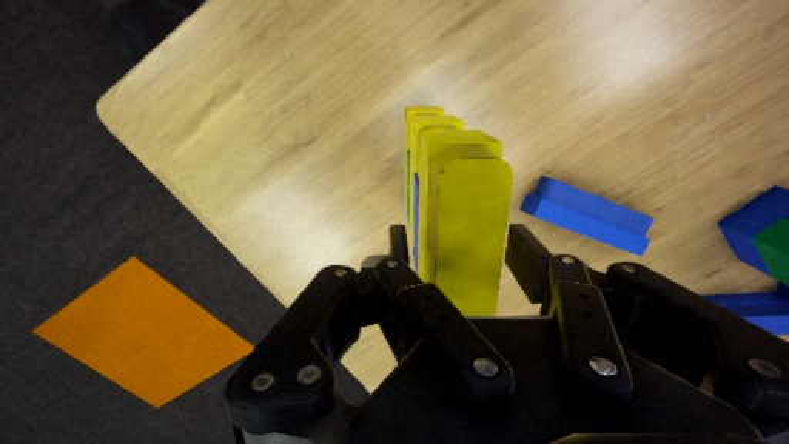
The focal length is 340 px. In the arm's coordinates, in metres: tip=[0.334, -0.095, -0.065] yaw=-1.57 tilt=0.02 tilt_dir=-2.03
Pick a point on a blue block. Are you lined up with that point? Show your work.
Blue block: at (731, 225)
Where the gripper would land: (453, 236)
Offset right in the picture: about 0.327 m
Offset up in the picture: about -0.069 m, after correcting for the viewing angle (in raw pixels, the point is above the landing spot)
Picture right, in the arm's axes = (cos(yaw), sin(yaw)) = (cos(-1.57), sin(-1.57)) = (0.001, -1.000)
Picture up, in the arm's axes = (-sin(yaw), cos(yaw)) = (1.000, 0.001)
Move = offset right * picture right + offset up * picture up = 0.327 * (0.001, -1.000) + (-0.069) * (1.000, 0.001) = (-0.069, -0.327) m
Target = tip + move = (0.334, -0.095) + (-0.069, -0.327) = (0.265, -0.422) m
Length of the move = sqrt((-0.069)^2 + (-0.327)^2) = 0.334 m
Lined up (within 0.02 m)? 0.334 >= 0.02, so no
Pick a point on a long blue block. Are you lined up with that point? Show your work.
Long blue block: at (564, 207)
Where the gripper would land: (453, 236)
Offset right in the picture: about 0.135 m
Offset up in the picture: about -0.039 m, after correcting for the viewing angle (in raw pixels, the point is above the landing spot)
Picture right, in the arm's axes = (cos(yaw), sin(yaw)) = (cos(-1.57), sin(-1.57)) = (0.001, -1.000)
Picture up, in the arm's axes = (-sin(yaw), cos(yaw)) = (1.000, 0.001)
Move = offset right * picture right + offset up * picture up = 0.135 * (0.001, -1.000) + (-0.039) * (1.000, 0.001) = (-0.039, -0.135) m
Target = tip + move = (0.334, -0.095) + (-0.039, -0.135) = (0.295, -0.230) m
Length of the move = sqrt((-0.039)^2 + (-0.135)^2) = 0.141 m
Lined up (within 0.02 m)? 0.141 >= 0.02, so no
